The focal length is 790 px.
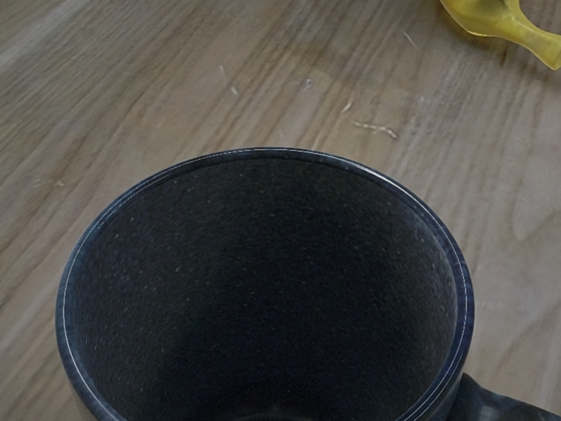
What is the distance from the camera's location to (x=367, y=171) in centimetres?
18.2

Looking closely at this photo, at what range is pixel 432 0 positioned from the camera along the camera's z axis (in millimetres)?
427

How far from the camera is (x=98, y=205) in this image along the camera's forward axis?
0.320 m

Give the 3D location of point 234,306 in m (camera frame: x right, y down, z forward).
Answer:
(-0.013, 0.027, 0.225)

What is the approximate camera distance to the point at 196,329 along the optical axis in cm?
22.4

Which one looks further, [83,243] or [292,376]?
[292,376]

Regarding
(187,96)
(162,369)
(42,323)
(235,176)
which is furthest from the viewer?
(187,96)

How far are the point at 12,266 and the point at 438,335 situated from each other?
0.182 m

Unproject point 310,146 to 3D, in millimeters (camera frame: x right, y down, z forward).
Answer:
(13, -28, 346)

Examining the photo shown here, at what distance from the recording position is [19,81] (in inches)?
14.72

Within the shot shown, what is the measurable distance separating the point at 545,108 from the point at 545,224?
7.4 cm

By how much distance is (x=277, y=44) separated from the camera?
0.397 metres

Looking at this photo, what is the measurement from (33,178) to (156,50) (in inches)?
3.94

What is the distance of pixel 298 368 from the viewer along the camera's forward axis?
0.243 m

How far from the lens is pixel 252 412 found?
250 mm

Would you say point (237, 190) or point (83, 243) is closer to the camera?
point (83, 243)

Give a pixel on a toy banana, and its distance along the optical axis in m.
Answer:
[464,9], 0.388 m

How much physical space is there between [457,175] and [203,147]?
10.9 centimetres
